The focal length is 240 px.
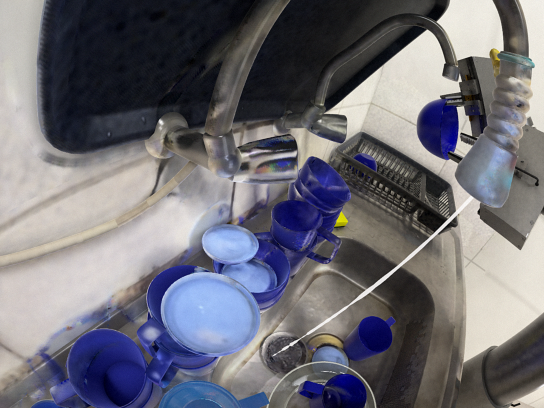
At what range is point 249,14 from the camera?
11.3 centimetres

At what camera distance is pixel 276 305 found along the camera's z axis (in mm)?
406

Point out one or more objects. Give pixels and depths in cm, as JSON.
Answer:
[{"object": "black dish rack", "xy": [432, 218], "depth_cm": 57.3}]

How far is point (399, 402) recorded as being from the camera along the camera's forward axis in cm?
26.8

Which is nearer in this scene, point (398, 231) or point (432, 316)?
point (432, 316)

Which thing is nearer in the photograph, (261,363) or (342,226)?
(261,363)

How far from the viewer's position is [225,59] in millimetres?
129

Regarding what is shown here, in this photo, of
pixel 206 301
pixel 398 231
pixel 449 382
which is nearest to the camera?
pixel 206 301

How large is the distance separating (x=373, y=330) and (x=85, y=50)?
0.583 meters

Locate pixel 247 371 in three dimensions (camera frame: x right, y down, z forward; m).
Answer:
(-0.044, 0.304, 0.355)

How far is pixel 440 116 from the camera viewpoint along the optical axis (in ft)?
0.892

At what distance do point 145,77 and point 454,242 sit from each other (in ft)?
2.888

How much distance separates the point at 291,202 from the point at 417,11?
396 mm

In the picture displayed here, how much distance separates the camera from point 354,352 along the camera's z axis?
382 millimetres

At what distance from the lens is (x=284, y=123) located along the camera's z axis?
0.347 metres

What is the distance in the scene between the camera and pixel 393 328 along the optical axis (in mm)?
473

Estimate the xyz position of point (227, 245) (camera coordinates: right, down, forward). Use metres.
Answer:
(-0.064, 0.059, 0.332)

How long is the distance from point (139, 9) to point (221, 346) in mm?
227
